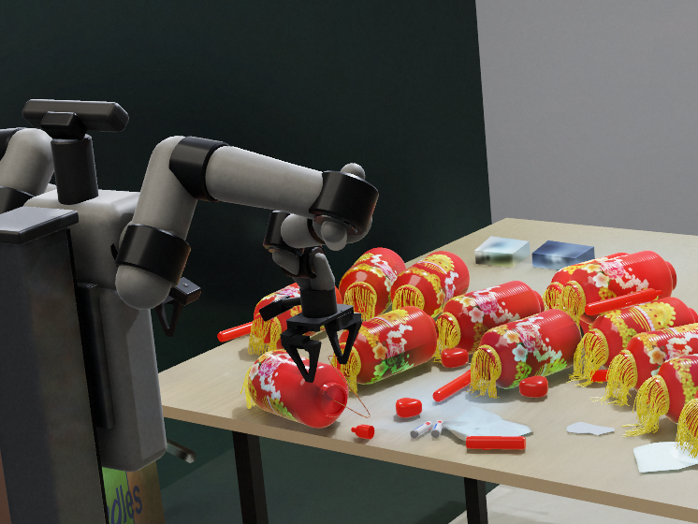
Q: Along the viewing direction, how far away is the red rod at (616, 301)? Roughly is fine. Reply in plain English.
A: I'd say 10 feet.
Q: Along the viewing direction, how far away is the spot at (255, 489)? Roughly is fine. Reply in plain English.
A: I'd say 11 feet.
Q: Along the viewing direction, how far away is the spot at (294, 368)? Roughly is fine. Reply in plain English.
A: I'd say 10 feet.
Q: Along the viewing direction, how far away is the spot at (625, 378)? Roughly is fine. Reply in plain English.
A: I'd say 10 feet.
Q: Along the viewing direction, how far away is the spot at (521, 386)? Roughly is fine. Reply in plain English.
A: I'd say 10 feet.
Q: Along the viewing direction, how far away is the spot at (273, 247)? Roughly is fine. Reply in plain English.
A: I'd say 9 feet.
